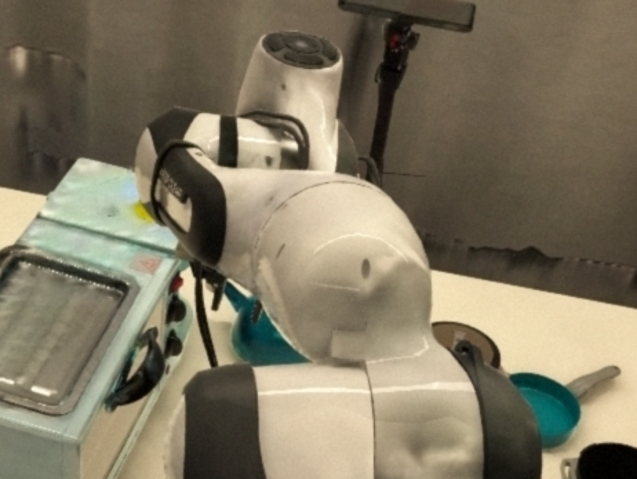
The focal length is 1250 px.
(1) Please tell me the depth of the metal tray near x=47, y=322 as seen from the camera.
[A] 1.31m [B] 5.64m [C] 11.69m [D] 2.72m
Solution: [A] 1.31m
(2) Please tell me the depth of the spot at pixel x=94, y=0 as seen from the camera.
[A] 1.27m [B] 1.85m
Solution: [B] 1.85m
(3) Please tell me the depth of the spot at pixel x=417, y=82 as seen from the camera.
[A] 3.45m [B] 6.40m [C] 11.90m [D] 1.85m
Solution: [D] 1.85m
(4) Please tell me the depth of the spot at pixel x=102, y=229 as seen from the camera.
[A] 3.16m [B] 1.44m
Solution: [B] 1.44m
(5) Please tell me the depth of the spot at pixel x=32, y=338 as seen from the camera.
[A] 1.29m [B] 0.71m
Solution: [A] 1.29m
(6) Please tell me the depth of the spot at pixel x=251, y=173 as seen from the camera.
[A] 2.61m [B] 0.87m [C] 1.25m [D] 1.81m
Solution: [B] 0.87m
